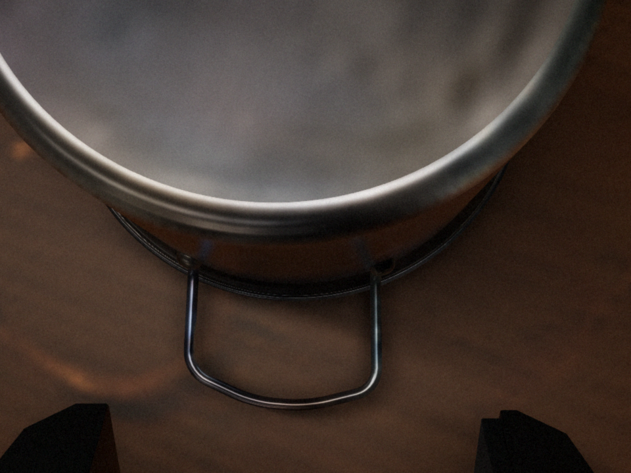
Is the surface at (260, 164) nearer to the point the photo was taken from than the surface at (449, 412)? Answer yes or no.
Yes
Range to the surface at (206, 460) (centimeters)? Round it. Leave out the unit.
16
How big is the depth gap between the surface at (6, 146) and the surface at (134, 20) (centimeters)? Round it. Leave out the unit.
7
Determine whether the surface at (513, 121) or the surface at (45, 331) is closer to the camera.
surface at (513, 121)
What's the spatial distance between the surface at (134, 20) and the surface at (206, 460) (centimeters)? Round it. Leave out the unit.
9
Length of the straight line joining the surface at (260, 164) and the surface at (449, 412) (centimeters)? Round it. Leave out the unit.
8
